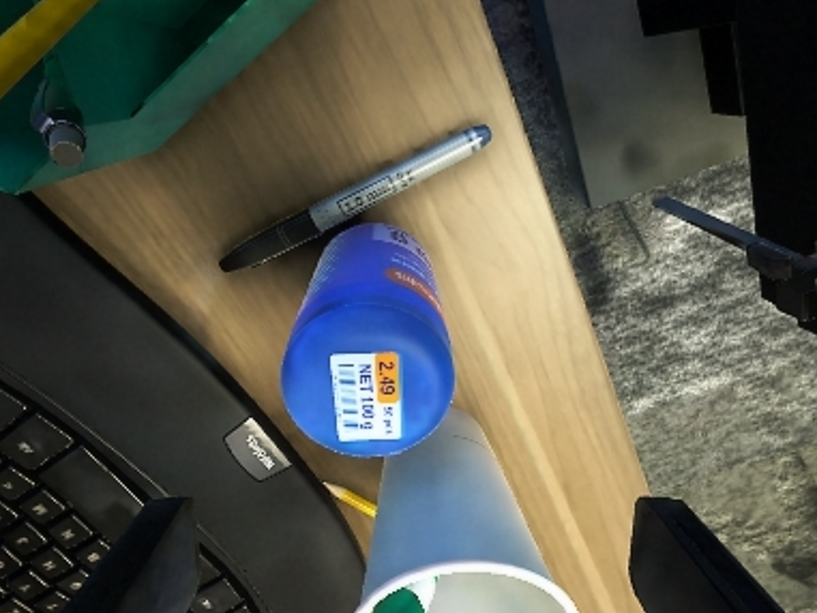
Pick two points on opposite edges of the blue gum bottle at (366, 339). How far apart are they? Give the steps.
True size ≈ 4.9 cm
Endpoints: (290, 339), (449, 339)
Apparent size = 449 − 290 = 159 px
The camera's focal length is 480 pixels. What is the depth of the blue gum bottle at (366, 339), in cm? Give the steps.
Depth = focal length × true size / apparent size = 480 × 4.9 / 159 = 14.8 cm
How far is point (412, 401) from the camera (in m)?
0.145
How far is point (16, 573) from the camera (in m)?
0.250
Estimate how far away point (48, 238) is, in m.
0.209
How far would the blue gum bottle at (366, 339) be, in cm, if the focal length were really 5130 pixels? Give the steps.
Depth = focal length × true size / apparent size = 5130 × 4.9 / 159 = 158.1 cm
